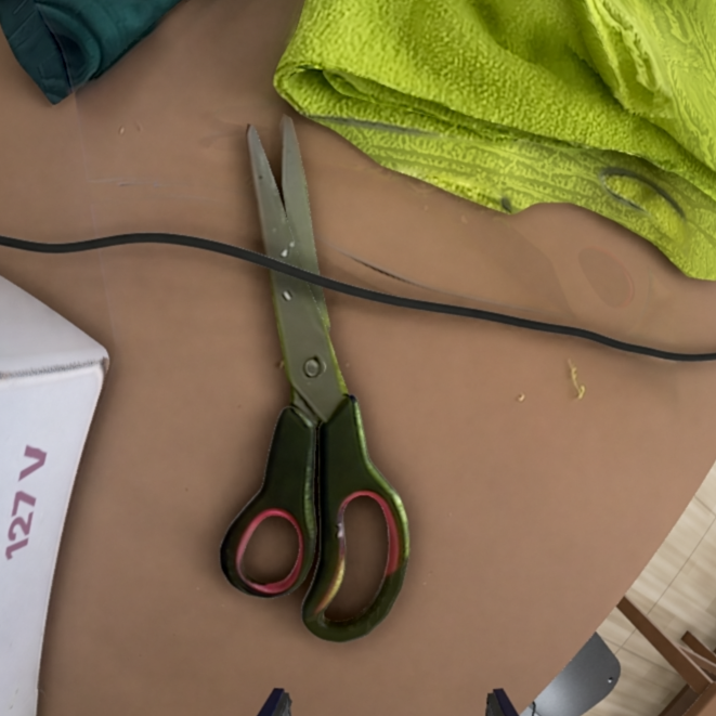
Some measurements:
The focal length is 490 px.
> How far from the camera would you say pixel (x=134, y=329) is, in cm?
Approximately 21.2 cm
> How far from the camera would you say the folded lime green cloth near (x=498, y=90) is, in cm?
Approximately 18.7 cm
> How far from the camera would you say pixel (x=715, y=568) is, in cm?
Approximately 104.2 cm
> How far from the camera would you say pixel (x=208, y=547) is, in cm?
Approximately 21.8 cm
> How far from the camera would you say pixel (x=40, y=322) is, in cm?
Approximately 18.1 cm
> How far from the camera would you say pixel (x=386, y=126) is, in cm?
Approximately 20.5 cm
